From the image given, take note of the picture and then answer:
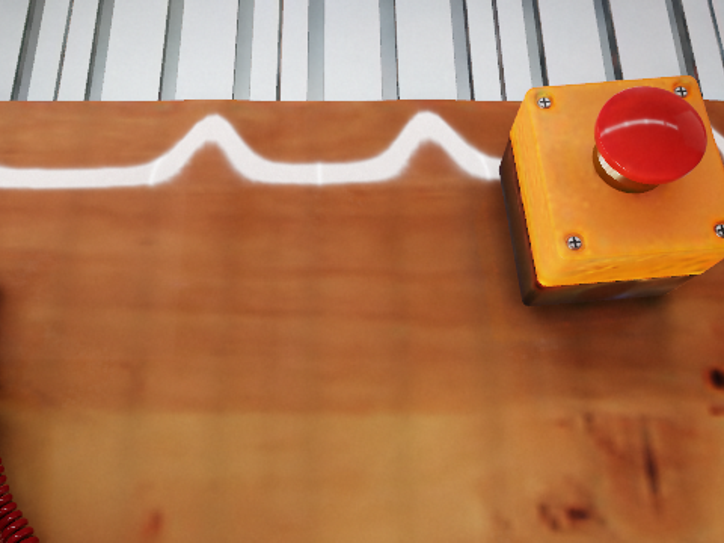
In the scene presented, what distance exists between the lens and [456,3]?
0.387 m

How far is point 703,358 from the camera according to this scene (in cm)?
30.5

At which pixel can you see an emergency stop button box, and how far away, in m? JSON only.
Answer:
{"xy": [622, 198], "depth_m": 0.260}

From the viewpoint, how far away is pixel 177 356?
30.4 centimetres

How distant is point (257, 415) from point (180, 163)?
13.5cm

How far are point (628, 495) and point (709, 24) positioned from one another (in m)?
0.259

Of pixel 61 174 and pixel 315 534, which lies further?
pixel 61 174

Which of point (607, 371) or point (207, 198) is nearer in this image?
point (607, 371)

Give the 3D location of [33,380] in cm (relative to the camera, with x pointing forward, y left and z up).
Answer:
(30.0, 15.0, -5.0)

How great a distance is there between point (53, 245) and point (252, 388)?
124mm

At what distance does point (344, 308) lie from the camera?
313 mm

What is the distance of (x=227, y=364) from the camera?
0.303 metres

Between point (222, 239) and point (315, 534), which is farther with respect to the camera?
point (222, 239)

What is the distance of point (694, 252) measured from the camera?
0.256 m

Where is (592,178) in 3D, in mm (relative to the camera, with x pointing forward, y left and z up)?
(263, -90, 36)

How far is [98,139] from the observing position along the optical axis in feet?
1.125

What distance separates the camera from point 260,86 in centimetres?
35.6

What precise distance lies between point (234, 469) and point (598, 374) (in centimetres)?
16.7
